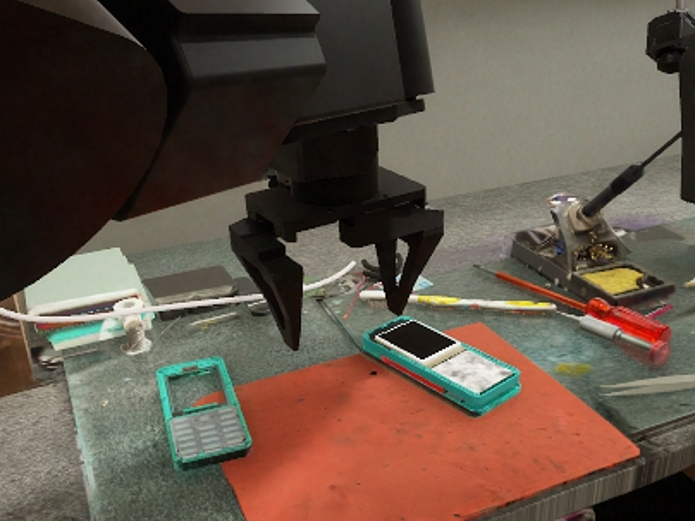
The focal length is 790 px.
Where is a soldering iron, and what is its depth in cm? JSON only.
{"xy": [601, 198], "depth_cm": 67.9}
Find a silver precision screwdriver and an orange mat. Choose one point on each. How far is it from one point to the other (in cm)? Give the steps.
Silver precision screwdriver: at (616, 336), depth ~ 62.9 cm
Orange mat: at (327, 458), depth ~ 51.5 cm
Offset across the image ~ 23.4 cm
Depth offset = 62.9 - 51.5 = 11.4 cm
Distance = sqrt(offset across the image**2 + depth offset**2) = sqrt(23.4**2 + 11.4**2) = 26.0 cm
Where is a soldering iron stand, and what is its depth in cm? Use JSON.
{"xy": [585, 246], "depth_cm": 71.7}
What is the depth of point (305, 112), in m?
0.32
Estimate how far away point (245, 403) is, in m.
0.57
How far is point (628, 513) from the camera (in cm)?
67.6
